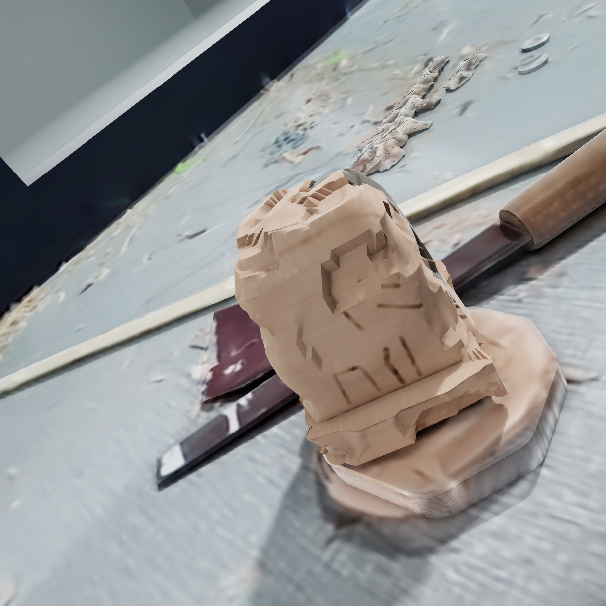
In this image, the depth of pixel (233,70) is roughly 883 millimetres.
Looking at the long chisel at (585,193) and the long pale stick at (505,171), what sits nearer the lens is the long chisel.
In the real scene, the long chisel at (585,193) and the tan carved block at (341,351) are separated by 142 millimetres, point to point.
Along the camera's viewing axis, pixel (203,339) is 360 millimetres out.
